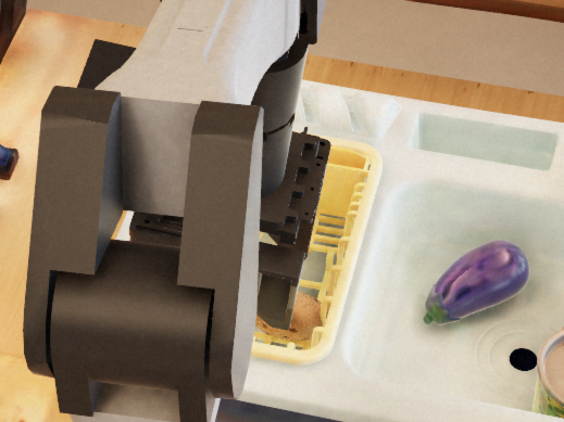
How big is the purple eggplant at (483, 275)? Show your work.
Real size ~ 7.1 cm
Opposite edges: (425, 301), (526, 258)
Size in pixels = sqrt((526 - 425)**2 + (301 - 258)**2) = 110 px
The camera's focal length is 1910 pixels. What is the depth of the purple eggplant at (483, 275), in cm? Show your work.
Depth = focal length * real size / size in pixels = 1910 * 7.1 / 110 = 123.3 cm
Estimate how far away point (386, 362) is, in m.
1.22
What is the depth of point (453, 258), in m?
1.27
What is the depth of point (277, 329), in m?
1.18
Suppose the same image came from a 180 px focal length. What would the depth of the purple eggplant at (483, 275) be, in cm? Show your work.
Depth = focal length * real size / size in pixels = 180 * 7.1 / 110 = 11.6 cm
